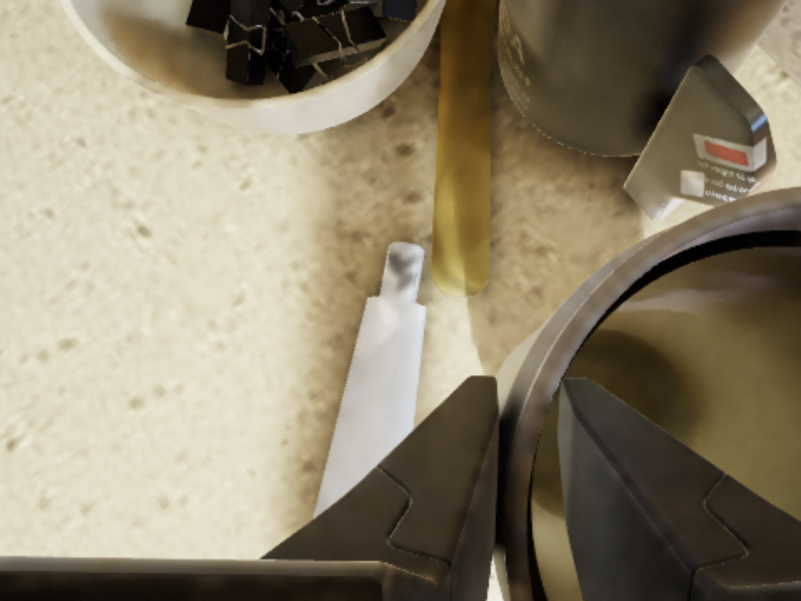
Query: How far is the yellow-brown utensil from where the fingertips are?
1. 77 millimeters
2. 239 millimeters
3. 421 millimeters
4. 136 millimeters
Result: 2
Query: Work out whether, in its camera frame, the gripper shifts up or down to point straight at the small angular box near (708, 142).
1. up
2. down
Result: 1
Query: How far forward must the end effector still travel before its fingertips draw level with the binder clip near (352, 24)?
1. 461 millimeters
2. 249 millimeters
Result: 2
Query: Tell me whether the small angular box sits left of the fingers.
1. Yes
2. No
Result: 2
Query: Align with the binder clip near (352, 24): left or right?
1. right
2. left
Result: 2
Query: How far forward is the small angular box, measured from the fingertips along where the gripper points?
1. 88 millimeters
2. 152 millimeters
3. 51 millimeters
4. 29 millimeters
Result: 2
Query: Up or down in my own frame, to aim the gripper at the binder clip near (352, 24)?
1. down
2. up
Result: 2
